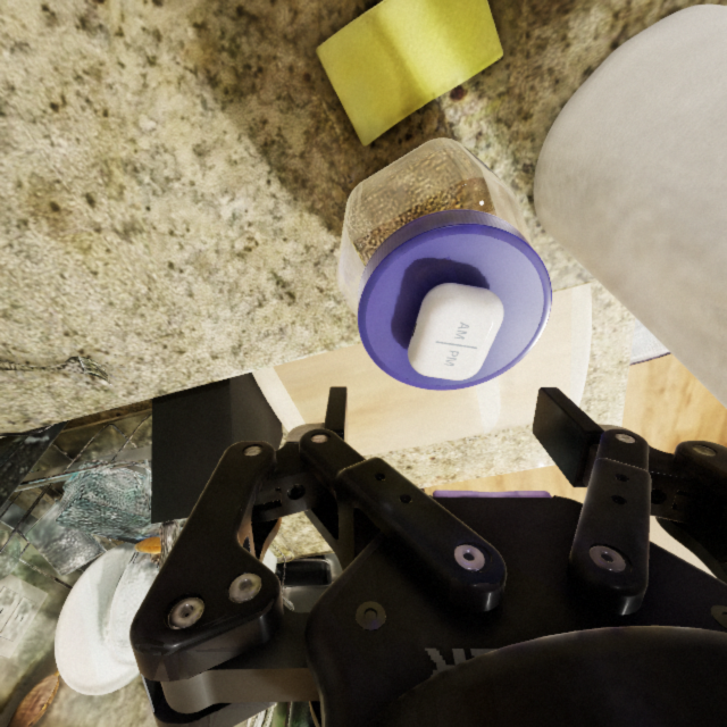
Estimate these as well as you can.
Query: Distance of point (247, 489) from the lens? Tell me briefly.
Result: The depth is 9.5 centimetres.
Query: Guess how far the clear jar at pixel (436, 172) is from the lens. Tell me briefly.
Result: The camera is 24.5 centimetres from the clear jar at pixel (436, 172).
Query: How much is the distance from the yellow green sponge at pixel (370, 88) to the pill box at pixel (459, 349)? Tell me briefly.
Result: ~21.3 centimetres
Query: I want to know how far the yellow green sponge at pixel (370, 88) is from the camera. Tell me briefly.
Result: It's roughly 28.8 centimetres from the lens.
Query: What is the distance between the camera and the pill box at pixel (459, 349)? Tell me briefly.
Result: Depth: 21.8 centimetres.
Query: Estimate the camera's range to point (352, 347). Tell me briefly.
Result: 56.6 centimetres from the camera.
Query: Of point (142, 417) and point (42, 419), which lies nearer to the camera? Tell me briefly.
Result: Point (42, 419), by the look of it.
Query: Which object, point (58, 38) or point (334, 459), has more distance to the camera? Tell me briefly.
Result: It would be point (58, 38).
